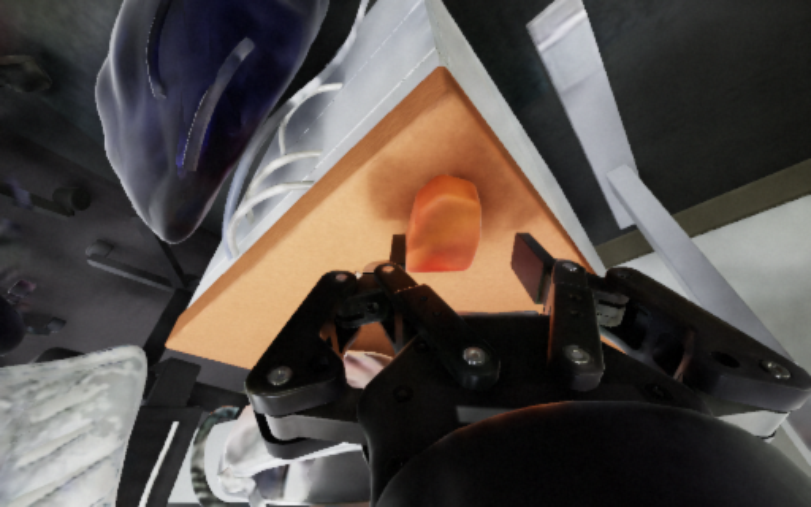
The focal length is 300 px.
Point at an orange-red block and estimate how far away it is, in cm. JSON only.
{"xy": [444, 209], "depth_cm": 15.6}
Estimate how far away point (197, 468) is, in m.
0.228
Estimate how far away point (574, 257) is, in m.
0.222
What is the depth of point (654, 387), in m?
0.074
